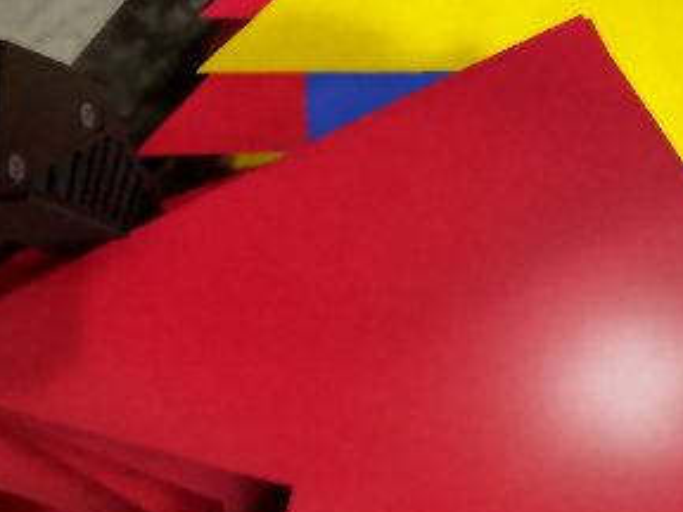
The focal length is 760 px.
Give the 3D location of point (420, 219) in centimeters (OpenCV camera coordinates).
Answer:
(1.9, -0.8, 17.3)

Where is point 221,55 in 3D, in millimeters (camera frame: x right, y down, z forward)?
(-35, -62, 245)

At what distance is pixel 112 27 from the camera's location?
14.81 inches

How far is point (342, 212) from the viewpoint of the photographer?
17.4cm

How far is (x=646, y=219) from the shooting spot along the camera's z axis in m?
0.171

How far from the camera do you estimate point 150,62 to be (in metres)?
0.373

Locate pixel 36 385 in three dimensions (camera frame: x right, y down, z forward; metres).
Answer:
(-0.064, 0.028, 0.174)

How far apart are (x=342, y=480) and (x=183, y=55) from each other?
0.860 feet

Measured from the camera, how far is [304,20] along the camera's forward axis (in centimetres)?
24.6

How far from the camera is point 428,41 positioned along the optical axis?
9.61 inches

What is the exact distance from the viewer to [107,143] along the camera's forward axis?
17.0 cm

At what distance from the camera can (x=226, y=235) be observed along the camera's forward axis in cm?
17.5

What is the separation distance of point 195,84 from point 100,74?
43 millimetres

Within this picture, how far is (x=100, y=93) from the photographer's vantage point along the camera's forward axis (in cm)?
16.8
